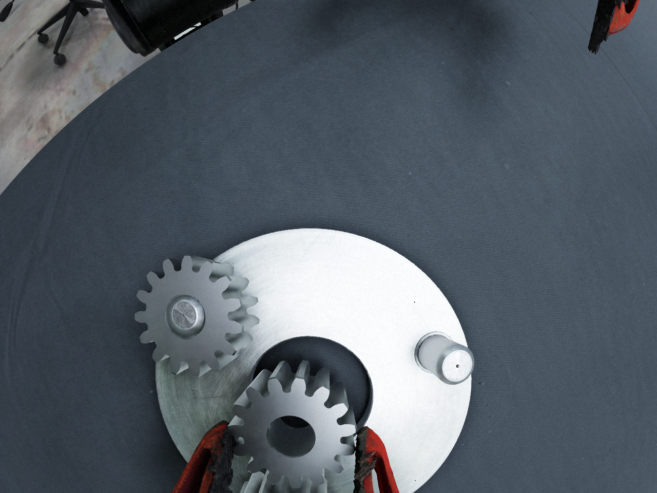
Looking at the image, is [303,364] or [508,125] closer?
[303,364]

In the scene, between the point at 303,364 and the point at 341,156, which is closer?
the point at 303,364

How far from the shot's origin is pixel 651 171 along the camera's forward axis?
14.4 cm

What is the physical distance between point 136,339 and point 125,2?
0.438 m

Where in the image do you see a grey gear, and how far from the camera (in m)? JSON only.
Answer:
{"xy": [254, 435], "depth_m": 0.094}

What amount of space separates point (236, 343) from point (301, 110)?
107 mm

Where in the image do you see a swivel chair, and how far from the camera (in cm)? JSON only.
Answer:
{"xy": [58, 57], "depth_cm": 110.5}

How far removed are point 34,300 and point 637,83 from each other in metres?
0.437

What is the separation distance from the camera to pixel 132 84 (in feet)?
0.494

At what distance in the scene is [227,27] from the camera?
15.4 cm

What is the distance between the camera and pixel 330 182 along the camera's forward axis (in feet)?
0.467

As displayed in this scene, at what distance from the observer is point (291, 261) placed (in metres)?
0.130

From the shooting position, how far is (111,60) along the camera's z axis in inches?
45.32

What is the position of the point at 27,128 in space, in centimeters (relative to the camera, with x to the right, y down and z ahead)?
(-153.8, -60.3, 112.0)

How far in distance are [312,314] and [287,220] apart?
4.1 cm

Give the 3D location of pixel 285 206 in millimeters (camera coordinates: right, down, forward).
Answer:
(-19, -17, 141)

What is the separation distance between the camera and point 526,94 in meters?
0.149

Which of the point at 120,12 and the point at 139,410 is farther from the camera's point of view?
the point at 120,12

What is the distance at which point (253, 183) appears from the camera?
142mm
